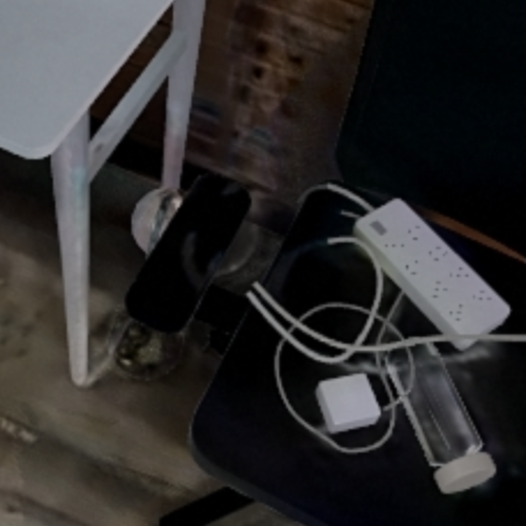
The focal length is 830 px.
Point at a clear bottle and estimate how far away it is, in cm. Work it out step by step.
Position in the image: (430, 395)
Edge pixels: (406, 411), (456, 388)
Apparent size = √((456 − 406)² + (411 − 388)²) = 55 px
Actual size ≈ 6.4 cm
Distance from the camera = focal length × actual size ÷ apparent size = 830 × 6.4 ÷ 55 = 96.6 cm
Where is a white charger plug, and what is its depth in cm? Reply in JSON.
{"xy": [349, 397], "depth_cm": 98.1}
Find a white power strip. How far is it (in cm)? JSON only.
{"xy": [467, 298], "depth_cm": 108.6}
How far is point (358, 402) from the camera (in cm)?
97.9
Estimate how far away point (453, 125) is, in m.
1.105
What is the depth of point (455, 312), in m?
1.070
